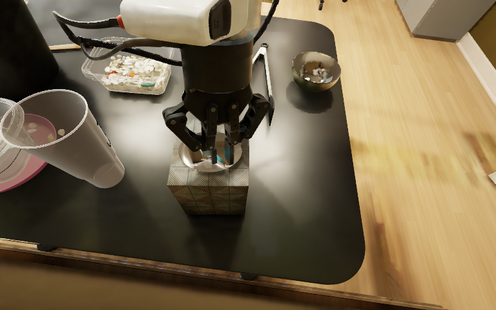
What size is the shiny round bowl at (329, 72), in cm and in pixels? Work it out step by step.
True span ≈ 12.6 cm
Edge pixels: (291, 72), (340, 72)
Span in pixels = 340 - 291 = 49 px
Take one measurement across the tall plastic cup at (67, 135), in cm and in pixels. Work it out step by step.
True span ≈ 10.1 cm
Edge pixels: (53, 165), (85, 100)
Span in pixels = sqrt((85 - 53)^2 + (165 - 100)^2) = 72 px
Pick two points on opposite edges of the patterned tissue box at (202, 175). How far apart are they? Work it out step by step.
True span ≈ 10.9 cm
Edge pixels: (168, 174), (249, 177)
Span in pixels = sqrt((249 - 168)^2 + (177 - 174)^2) = 81 px
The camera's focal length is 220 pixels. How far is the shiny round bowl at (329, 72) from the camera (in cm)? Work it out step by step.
Depth = focal length * true span / span in pixels = 220 * 12.6 / 49 = 56.6 cm
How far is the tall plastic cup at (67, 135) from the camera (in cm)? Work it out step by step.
Depth = focal length * true span / span in pixels = 220 * 10.1 / 72 = 30.9 cm
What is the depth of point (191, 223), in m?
0.394
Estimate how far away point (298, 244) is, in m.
0.387
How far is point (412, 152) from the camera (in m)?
1.379
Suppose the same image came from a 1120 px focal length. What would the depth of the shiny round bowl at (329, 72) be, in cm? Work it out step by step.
Depth = focal length * true span / span in pixels = 1120 * 12.6 / 49 = 288.0 cm
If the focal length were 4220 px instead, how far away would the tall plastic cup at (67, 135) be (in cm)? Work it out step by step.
Depth = focal length * true span / span in pixels = 4220 * 10.1 / 72 = 592.0 cm
